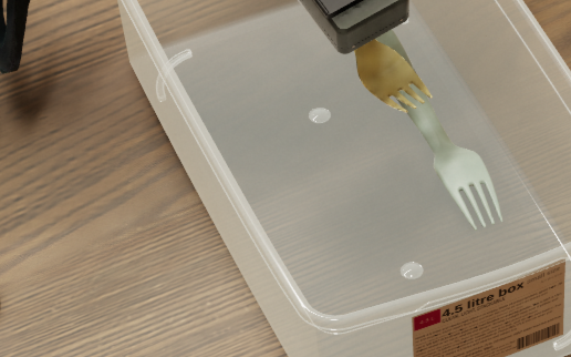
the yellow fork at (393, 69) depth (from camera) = 5.4 feet
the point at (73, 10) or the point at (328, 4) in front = The point at (328, 4)
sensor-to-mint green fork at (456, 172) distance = 5.5 feet
